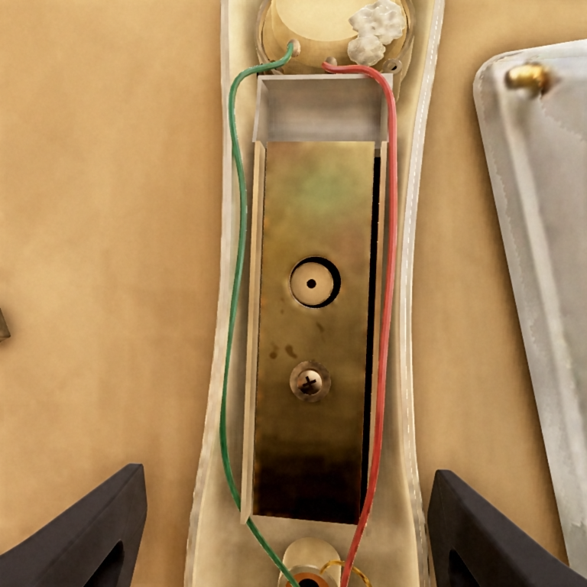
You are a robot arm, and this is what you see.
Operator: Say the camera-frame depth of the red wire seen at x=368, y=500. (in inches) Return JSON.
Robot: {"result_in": 3.8}
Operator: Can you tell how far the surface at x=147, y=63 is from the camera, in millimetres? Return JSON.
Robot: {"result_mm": 153}
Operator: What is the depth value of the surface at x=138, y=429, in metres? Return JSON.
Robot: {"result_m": 0.143}
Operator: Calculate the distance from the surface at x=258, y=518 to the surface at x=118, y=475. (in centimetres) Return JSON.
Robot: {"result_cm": 4.2}
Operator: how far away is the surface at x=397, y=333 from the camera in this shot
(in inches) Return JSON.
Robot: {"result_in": 3.8}
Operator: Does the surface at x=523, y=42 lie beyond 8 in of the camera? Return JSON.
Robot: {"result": false}
